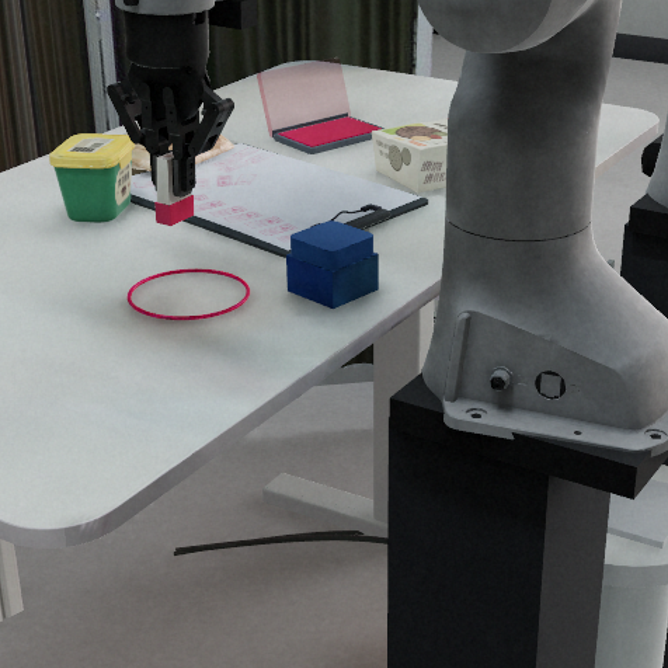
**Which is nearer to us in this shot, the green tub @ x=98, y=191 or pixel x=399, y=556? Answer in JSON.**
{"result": "pixel x=399, y=556"}

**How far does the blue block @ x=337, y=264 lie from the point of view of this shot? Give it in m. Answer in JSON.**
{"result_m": 1.25}

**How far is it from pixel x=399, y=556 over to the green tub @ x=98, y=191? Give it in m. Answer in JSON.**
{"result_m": 0.56}

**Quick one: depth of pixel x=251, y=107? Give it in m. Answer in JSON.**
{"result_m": 1.87}

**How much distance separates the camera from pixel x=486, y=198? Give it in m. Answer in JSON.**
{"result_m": 0.97}

